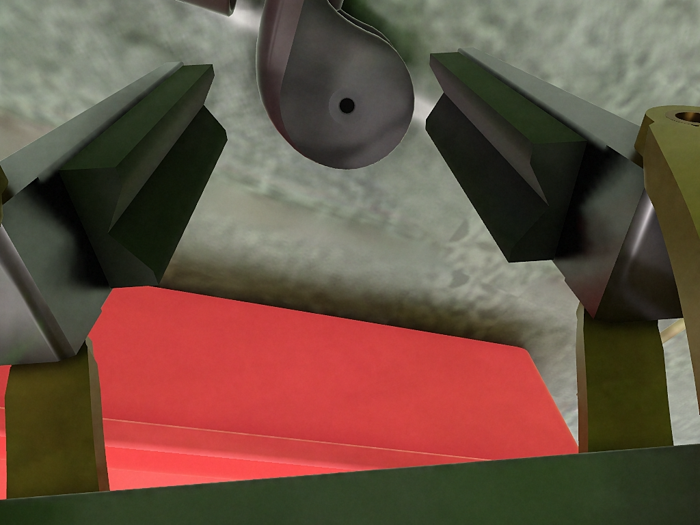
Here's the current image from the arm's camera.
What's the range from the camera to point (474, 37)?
Roughly 14.5 centimeters.

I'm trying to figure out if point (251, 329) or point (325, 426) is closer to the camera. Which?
Point (325, 426).

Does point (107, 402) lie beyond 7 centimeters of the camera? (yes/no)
Yes.

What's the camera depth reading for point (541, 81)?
Roughly 8.4 centimeters.

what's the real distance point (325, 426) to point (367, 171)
Roughly 9.6 centimeters.

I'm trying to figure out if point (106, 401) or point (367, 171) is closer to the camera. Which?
Point (106, 401).

